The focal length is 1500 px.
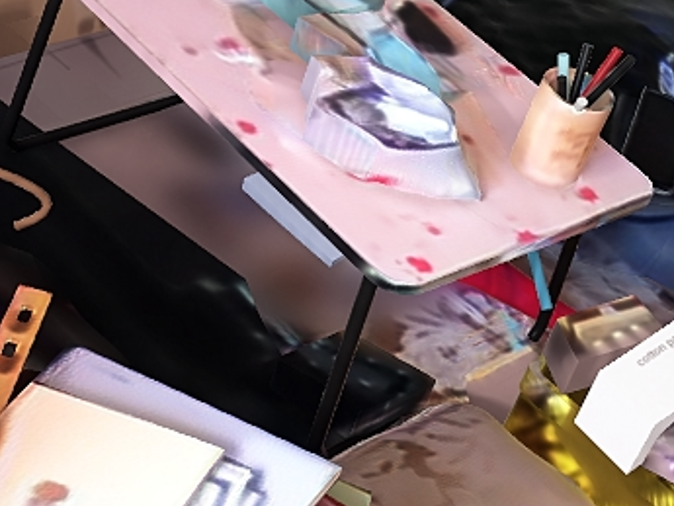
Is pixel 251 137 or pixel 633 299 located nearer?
pixel 251 137

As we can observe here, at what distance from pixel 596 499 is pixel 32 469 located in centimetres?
63.9

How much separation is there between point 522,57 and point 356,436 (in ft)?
2.107

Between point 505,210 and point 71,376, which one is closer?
point 71,376

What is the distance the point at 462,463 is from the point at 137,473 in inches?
18.03

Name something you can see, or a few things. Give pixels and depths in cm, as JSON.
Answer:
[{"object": "pink folding lap table", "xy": [170, 6], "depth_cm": 154.1}, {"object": "purple white container", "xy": [403, 126], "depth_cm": 137.9}]

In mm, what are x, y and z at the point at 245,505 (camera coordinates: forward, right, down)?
(1015, -62, 171)

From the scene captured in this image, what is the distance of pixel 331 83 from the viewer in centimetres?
142.1

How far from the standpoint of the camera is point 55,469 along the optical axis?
1006 millimetres

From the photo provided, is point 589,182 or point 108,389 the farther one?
point 589,182

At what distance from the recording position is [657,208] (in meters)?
1.782

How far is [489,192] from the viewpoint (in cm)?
144.3

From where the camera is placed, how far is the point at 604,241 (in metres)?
1.812

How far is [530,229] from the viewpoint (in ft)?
4.642

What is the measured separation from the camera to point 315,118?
1402mm

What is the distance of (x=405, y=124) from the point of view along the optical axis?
4.526 ft

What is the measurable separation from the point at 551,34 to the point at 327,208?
0.737 m

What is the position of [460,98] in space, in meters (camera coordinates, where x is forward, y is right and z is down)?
(1.559, 0.128, -0.160)
